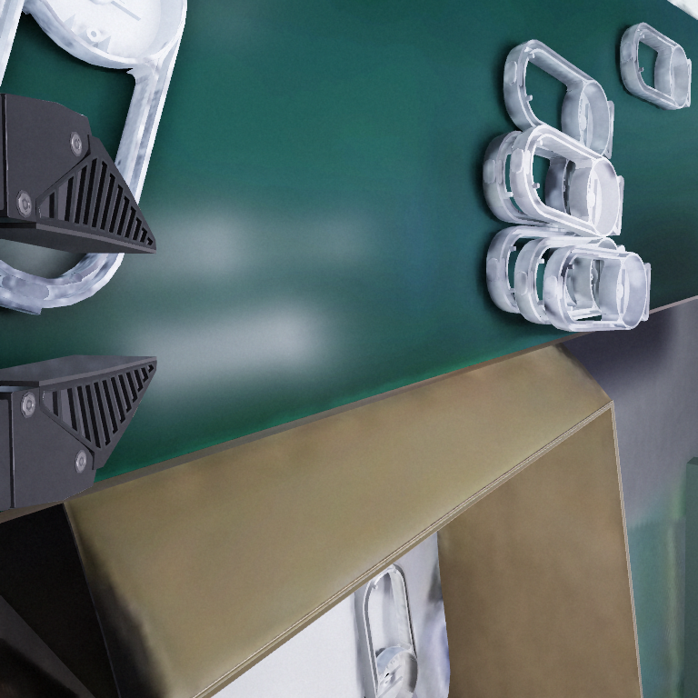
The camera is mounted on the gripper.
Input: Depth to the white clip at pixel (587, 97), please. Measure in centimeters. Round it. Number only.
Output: 56
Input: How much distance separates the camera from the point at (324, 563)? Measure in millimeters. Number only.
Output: 323
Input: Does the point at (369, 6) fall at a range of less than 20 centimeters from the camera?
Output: no
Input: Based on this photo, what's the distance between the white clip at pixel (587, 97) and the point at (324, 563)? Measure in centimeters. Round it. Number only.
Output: 46
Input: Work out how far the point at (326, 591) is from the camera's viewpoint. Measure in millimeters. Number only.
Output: 313
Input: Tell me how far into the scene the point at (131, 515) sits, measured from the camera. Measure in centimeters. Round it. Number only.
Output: 30
